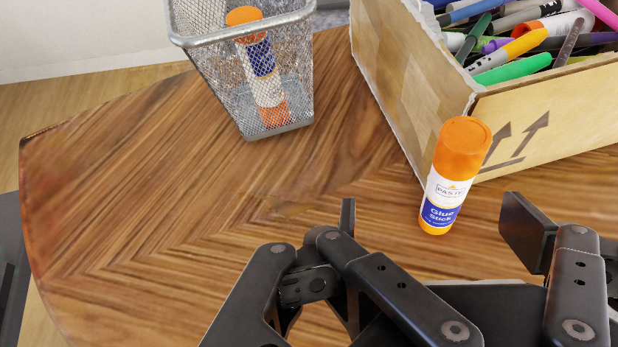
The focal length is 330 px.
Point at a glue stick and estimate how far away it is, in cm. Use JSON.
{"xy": [441, 219], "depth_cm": 23.4}
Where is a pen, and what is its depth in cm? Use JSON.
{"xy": [472, 43], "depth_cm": 27.7}
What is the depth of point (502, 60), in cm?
26.4
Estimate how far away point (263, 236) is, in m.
0.264
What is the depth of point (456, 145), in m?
0.175
